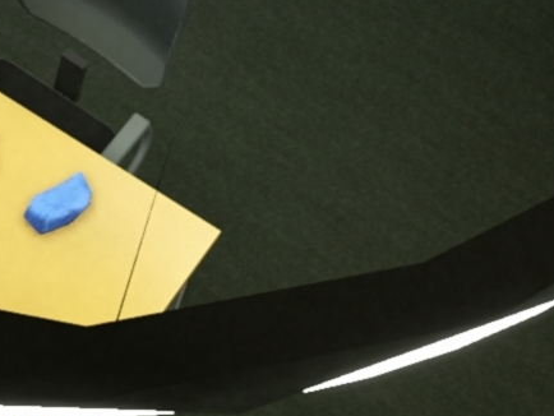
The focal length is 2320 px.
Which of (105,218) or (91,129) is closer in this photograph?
(105,218)

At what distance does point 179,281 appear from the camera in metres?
4.695

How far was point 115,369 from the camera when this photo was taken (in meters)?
2.494

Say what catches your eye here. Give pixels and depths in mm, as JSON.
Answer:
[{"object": "blue cloth", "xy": [59, 199], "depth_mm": 4714}]

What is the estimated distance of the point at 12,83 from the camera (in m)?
5.248

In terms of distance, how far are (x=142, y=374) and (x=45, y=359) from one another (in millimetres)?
106

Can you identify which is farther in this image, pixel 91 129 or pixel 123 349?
pixel 91 129

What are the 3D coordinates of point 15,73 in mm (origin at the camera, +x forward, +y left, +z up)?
(5263, 593, 306)

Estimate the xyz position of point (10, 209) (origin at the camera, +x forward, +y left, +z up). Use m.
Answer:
(4.698, 0.541, -0.004)

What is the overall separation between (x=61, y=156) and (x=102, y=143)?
0.440 metres

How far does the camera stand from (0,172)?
473.5 cm

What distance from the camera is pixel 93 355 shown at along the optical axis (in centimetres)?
249.7

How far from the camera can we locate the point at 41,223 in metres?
4.681

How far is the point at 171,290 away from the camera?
4.681m

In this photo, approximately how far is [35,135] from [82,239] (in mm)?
256

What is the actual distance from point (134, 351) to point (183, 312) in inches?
2.94

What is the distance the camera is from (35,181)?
15.553 feet
